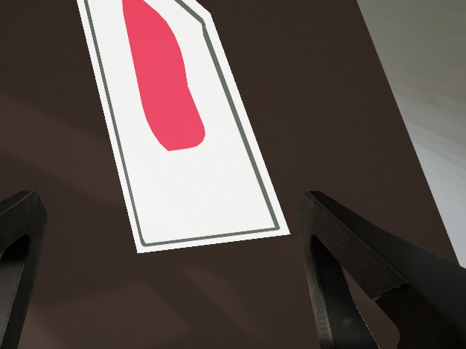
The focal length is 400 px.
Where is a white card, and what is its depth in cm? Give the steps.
Position in the image: (192, 155)
Edge pixels: (105, 117), (236, 85)
Size in the image = √((236 - 105)² + (117 - 85)²) = 135 px
Physical size ≈ 4.3 cm
Depth = focal length × physical size / size in the image = 400 × 4.3 / 135 = 12.7 cm
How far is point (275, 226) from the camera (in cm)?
14.2
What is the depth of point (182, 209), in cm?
14.0
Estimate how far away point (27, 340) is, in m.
0.166
